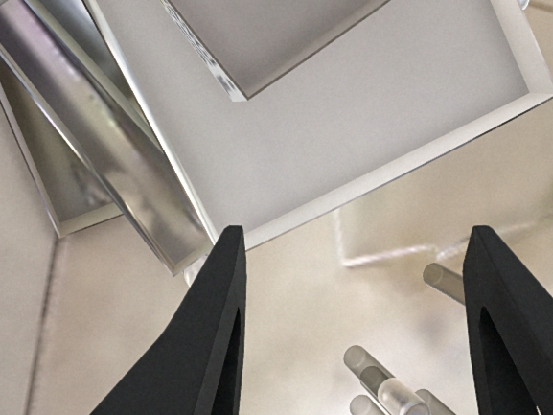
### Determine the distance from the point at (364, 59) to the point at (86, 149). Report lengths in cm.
13.4cm.

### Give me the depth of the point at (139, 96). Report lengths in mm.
262mm.

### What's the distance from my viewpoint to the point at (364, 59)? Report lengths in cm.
27.9cm.

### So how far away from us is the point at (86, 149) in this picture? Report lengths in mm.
319mm.

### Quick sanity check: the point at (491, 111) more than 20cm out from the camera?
Yes.

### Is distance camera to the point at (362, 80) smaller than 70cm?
Yes.

